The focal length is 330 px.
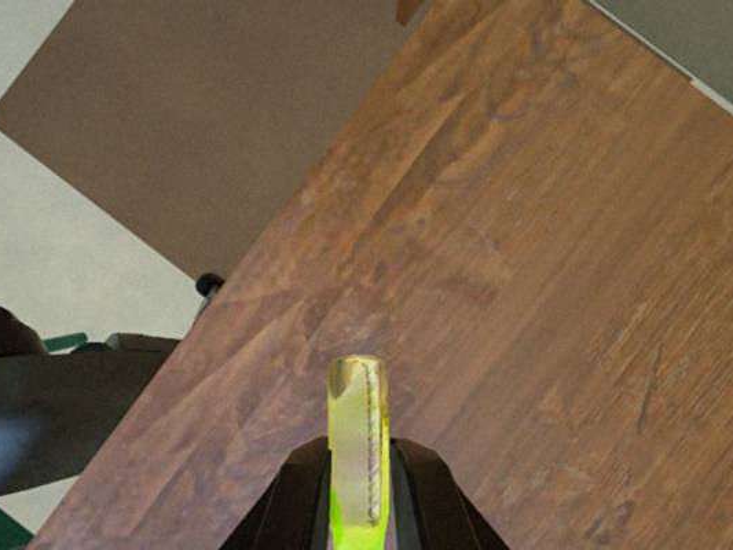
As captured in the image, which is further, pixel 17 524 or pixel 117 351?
pixel 17 524

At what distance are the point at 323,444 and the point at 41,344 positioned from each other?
272 millimetres

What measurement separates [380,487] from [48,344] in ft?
3.263

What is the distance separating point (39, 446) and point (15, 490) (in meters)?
0.042

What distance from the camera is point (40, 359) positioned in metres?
0.211

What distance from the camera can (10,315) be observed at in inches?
9.41

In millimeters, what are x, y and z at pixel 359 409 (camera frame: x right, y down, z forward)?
(-2, 32, 78)

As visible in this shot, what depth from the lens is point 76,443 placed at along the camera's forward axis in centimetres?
22.2

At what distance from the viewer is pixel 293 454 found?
7.1 centimetres

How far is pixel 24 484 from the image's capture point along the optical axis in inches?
8.32

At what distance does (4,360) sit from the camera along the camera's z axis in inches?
7.74

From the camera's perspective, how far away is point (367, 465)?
75mm

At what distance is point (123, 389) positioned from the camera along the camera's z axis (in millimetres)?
244

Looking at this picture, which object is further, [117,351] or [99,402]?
[117,351]

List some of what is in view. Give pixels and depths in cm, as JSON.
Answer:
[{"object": "yellow screwdriver", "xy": [359, 497], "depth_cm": 7.4}]

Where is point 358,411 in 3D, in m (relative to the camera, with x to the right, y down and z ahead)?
(-0.002, 0.032, 0.077)

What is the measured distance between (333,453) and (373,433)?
1.2cm

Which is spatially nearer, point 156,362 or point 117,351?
point 117,351
